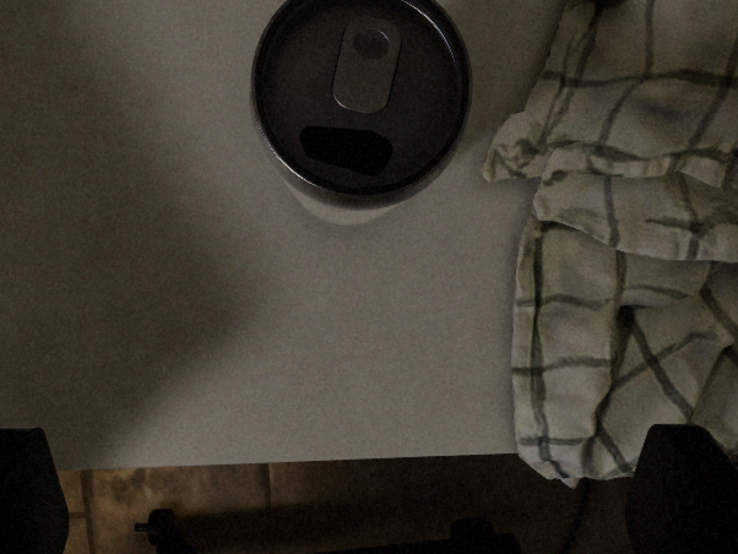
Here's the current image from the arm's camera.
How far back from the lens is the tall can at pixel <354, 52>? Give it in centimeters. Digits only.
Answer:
15.4
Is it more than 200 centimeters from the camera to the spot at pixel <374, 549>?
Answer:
nope
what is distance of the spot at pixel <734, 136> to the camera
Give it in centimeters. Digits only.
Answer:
28.4
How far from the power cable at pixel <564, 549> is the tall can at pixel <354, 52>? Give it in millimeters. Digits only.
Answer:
1129
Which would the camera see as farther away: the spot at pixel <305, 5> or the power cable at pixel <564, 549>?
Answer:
power cable at pixel <564, 549>
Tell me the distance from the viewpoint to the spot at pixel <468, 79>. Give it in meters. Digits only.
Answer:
0.152
